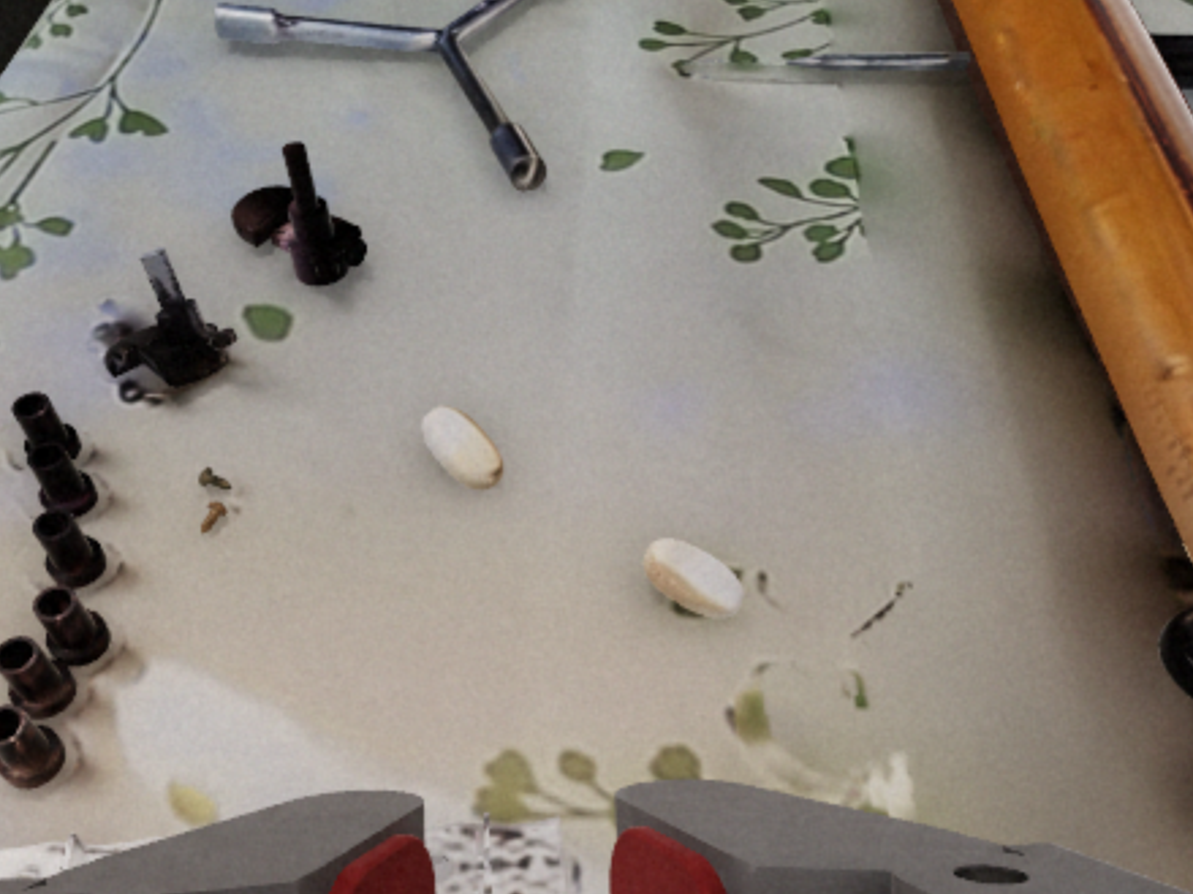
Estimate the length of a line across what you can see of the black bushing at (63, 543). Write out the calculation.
Real size ~ 1.6 cm
Edge pixels: (43, 513), (90, 583)
Size in pixels = sqrt((90 - 43)**2 + (583 - 513)**2) = 84 px
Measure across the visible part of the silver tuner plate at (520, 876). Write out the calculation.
Real size ~ 1.9 cm
Edge pixels: (451, 865), (564, 859)
Size in pixels = sqrt((564 - 451)**2 + (865 - 859)**2) = 113 px
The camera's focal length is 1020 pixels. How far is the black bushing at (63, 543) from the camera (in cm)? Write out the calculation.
Depth = focal length * real size / size in pixels = 1020 * 1.6 / 84 = 19.4 cm
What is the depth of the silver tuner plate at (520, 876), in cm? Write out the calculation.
Depth = focal length * real size / size in pixels = 1020 * 1.9 / 113 = 17.2 cm
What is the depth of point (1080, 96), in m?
0.263
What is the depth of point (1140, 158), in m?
0.246
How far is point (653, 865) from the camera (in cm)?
11.5
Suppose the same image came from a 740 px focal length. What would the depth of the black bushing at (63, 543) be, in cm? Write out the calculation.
Depth = focal length * real size / size in pixels = 740 * 1.6 / 84 = 14.1 cm
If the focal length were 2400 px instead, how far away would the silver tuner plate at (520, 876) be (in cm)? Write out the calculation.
Depth = focal length * real size / size in pixels = 2400 * 1.9 / 113 = 40.4 cm
